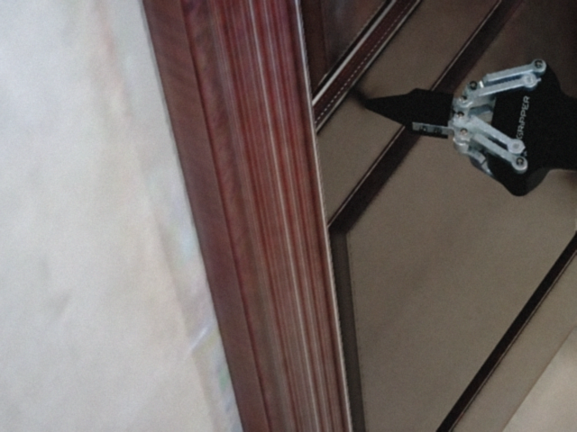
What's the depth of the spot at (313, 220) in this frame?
112 cm
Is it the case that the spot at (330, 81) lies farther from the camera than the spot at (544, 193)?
no
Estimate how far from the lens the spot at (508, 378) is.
227 cm
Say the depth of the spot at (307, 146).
106 cm
